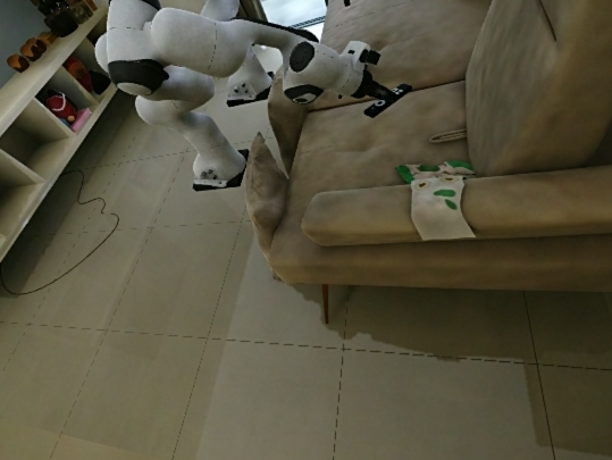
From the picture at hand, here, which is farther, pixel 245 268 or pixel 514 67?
pixel 245 268

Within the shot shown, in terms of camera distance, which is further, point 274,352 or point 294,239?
point 274,352

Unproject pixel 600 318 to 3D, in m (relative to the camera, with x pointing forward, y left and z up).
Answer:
(1.034, -0.894, -0.270)

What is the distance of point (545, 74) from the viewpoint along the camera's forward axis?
65.4 centimetres

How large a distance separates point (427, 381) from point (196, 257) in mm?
1196

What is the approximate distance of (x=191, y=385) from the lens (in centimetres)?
136.3

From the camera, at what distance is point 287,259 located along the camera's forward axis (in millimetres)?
1070

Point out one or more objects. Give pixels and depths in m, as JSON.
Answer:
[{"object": "pillow", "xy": [271, 183], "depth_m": 1.189}]

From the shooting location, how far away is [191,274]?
5.516 ft

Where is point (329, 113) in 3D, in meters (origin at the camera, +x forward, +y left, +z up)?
(1.416, -0.099, 0.487)

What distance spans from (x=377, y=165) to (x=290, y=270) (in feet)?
1.491

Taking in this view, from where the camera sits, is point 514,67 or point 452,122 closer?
point 514,67

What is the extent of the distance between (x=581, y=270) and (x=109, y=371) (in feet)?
5.879

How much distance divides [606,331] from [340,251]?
830mm

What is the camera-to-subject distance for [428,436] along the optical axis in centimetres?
101.8

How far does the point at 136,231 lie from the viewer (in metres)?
2.007

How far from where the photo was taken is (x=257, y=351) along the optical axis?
1.347 meters

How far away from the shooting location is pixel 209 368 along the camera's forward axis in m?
1.376
